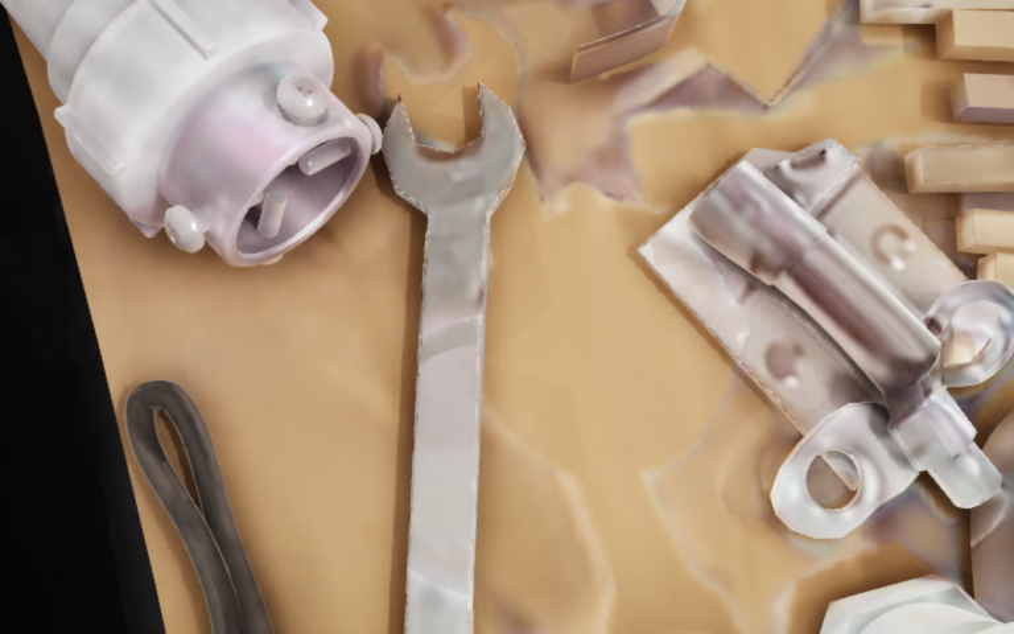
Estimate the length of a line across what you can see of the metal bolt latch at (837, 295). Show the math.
Actual size ≈ 6.2 cm
Opposite edges: (758, 148), (940, 487)
Size in pixels = sqrt((940 - 758)^2 + (487 - 148)^2) = 385 px
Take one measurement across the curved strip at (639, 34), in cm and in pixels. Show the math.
Actual size ≈ 2.2 cm
Opposite edges: (570, 78), (683, 6)
Size in pixels = sqrt((683 - 570)^2 + (78 - 6)^2) = 134 px
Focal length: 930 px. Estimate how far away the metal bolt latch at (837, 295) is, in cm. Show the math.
Depth = focal length * actual size / size in pixels = 930 * 6.2 / 385 = 15.0 cm
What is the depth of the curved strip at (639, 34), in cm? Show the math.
Depth = focal length * actual size / size in pixels = 930 * 2.2 / 134 = 15.3 cm
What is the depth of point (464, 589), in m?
0.148
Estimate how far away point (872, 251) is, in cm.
15.7
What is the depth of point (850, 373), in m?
0.154
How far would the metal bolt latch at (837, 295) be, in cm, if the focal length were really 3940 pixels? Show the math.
Depth = focal length * actual size / size in pixels = 3940 * 6.2 / 385 = 63.4 cm
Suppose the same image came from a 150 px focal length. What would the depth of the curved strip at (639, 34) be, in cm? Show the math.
Depth = focal length * actual size / size in pixels = 150 * 2.2 / 134 = 2.5 cm
